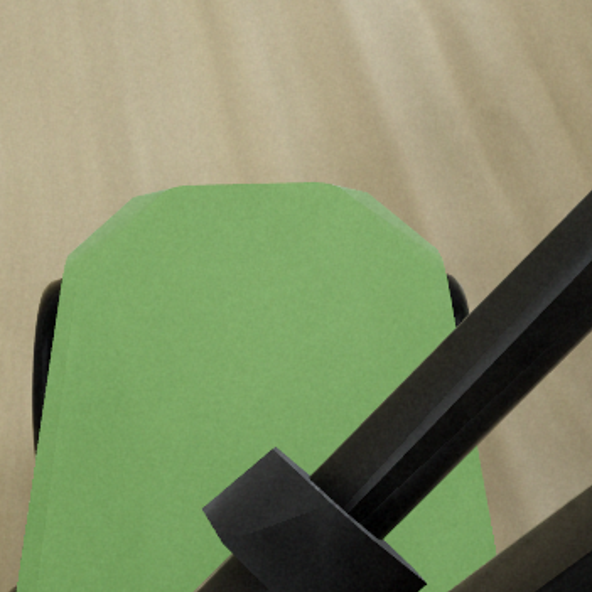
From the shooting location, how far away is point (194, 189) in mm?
181

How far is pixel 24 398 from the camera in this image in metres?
0.22

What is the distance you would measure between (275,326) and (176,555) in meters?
0.04

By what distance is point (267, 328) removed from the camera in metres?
0.16

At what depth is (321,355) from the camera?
6.15 inches

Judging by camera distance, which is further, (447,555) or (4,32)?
(4,32)

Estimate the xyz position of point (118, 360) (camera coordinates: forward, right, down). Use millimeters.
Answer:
(156, -22, 8)

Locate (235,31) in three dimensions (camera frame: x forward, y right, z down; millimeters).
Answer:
(282, -14, -60)

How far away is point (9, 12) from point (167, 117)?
50 millimetres

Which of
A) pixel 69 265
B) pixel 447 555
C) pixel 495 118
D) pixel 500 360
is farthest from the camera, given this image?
pixel 495 118

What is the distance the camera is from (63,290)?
16.8 cm

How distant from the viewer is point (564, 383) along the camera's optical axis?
23.0 cm

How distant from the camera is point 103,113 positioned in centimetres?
26.4

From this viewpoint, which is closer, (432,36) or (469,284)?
(469,284)

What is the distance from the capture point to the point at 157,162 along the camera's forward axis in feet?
0.84

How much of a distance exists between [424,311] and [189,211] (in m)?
0.04

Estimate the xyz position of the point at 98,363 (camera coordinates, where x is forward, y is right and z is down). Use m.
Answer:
(0.156, -0.025, 0.008)

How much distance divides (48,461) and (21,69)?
0.15 m

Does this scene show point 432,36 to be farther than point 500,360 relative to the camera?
Yes

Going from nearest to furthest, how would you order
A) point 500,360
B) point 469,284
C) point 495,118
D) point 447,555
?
point 500,360
point 447,555
point 469,284
point 495,118

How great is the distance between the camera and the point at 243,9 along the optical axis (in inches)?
11.31

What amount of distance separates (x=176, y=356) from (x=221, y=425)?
0.042ft

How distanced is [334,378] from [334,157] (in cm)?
11.4
